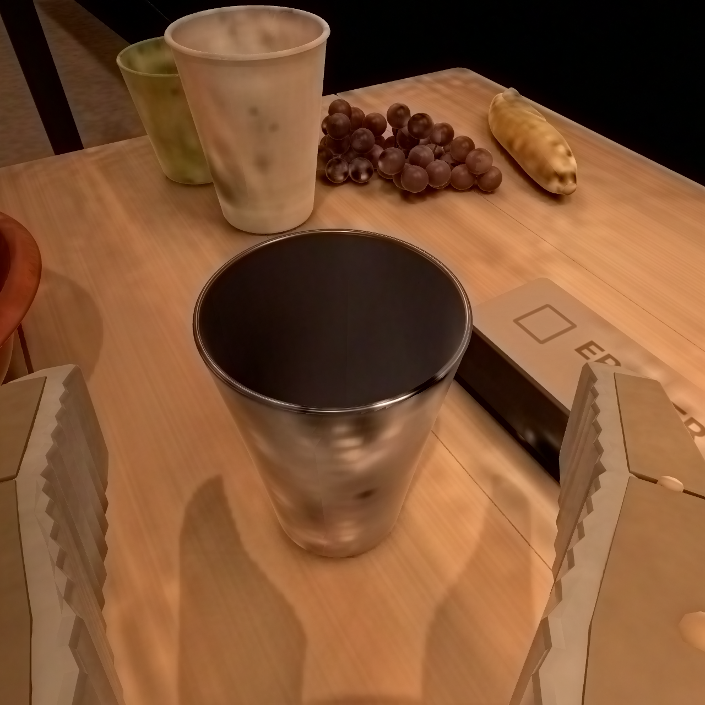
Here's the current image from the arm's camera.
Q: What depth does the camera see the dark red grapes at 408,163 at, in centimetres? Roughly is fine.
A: Around 40 centimetres
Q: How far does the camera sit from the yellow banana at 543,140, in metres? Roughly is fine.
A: Around 0.39 metres
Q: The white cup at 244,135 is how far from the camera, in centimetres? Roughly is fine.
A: Around 30 centimetres
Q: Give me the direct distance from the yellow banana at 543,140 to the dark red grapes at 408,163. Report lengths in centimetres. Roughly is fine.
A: Around 9 centimetres
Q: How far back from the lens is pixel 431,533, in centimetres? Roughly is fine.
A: Around 22 centimetres
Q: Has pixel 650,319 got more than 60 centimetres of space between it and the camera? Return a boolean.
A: False
